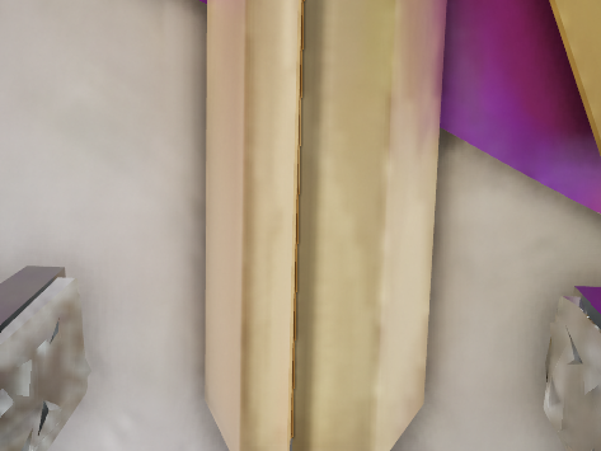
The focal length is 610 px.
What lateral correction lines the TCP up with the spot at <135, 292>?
Left: 1.1 inches.

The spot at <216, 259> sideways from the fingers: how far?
Left: 0.6 inches.

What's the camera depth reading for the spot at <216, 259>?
3.3 inches.

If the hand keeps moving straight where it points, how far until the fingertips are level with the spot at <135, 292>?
0.8 inches.

